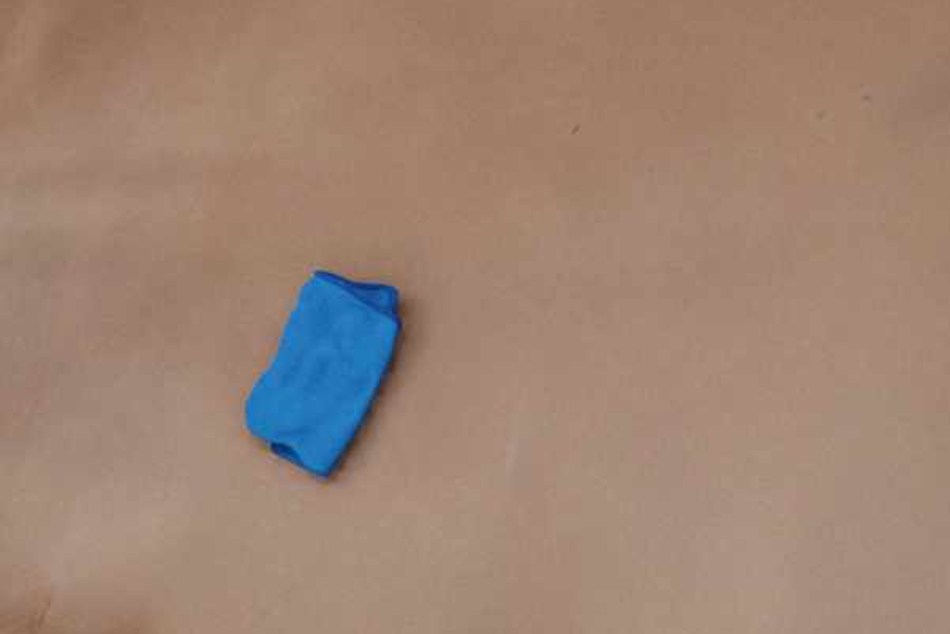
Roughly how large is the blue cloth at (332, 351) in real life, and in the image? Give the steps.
Real size ≈ 16.7 cm
Opposite edges: (281, 458), (366, 283)
Size in pixels = √((366 - 281)² + (458 - 283)²) = 195 px
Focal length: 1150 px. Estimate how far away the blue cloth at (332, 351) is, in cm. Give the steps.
Distance = focal length × real size / size in pixels = 1150 × 16.7 / 195 = 98.5 cm
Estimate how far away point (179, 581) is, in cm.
98.2
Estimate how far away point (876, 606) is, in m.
0.687
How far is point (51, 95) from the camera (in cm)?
140.3
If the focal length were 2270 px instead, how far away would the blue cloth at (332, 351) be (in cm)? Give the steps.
Distance = focal length × real size / size in pixels = 2270 × 16.7 / 195 = 194.4 cm
